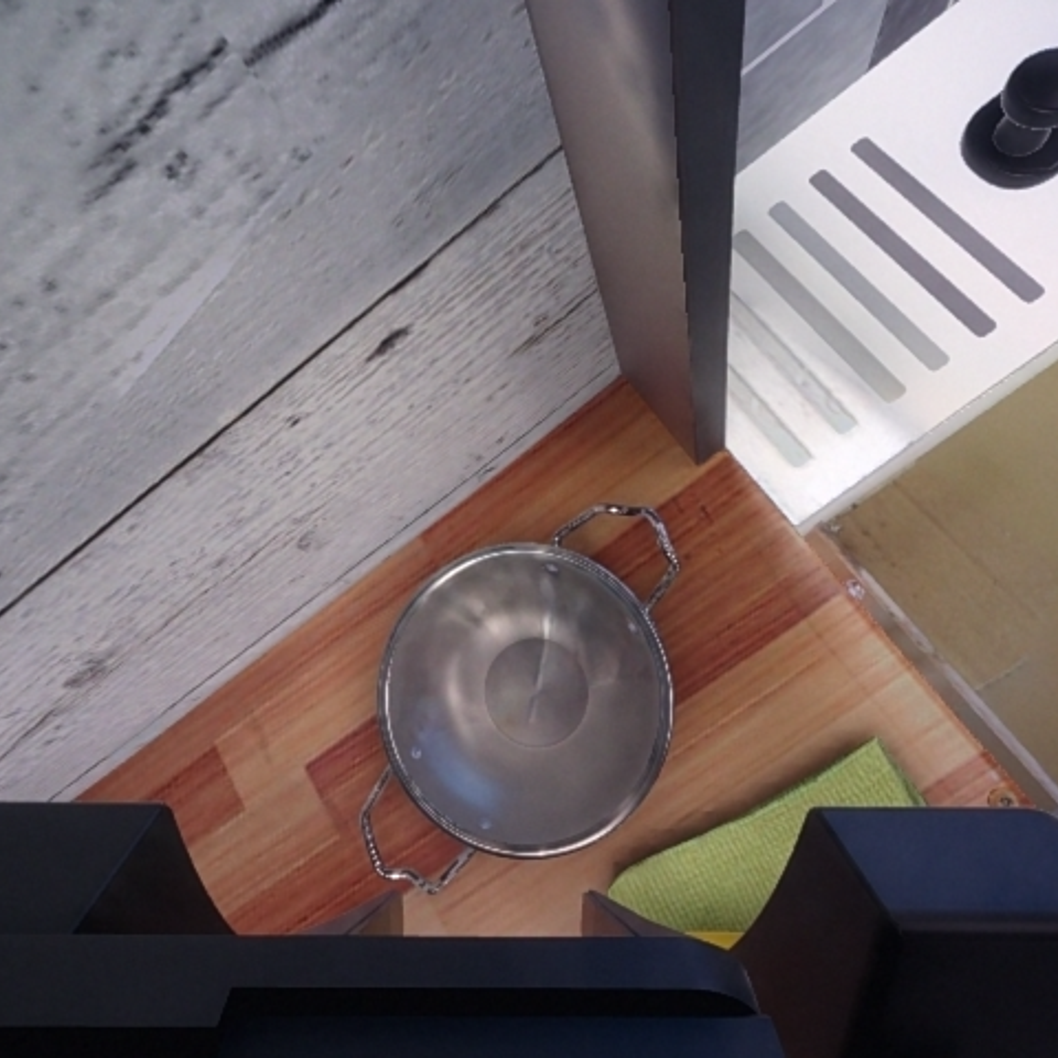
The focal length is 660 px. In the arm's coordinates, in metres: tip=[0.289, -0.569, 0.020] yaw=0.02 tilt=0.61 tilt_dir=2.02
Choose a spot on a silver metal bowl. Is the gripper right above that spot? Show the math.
Silver metal bowl: pixel (521, 750)
Going straight down, the gripper lands at: (549, 835)
Gap right in the picture: about -0.016 m
Gap up in the picture: about 0.021 m
Picture right, in the arm's axes = (cos(yaw), sin(yaw)) = (cos(0.02), sin(0.02)) = (1.000, 0.020)
Picture up, in the arm's axes = (-sin(yaw), cos(yaw)) = (-0.020, 1.000)
Move = gap right * picture right + gap up * picture up = -0.016 * (1.000, 0.020) + 0.021 * (-0.020, 1.000) = (-0.016, 0.021) m
Goal = tip + move = (0.289, -0.569) + (-0.016, 0.021) = (0.273, -0.548) m
Distance to move = sqrt((-0.016)^2 + 0.021^2) = 0.026 m
Lined up (within 0.02 m)? 0.026 >= 0.02, so no
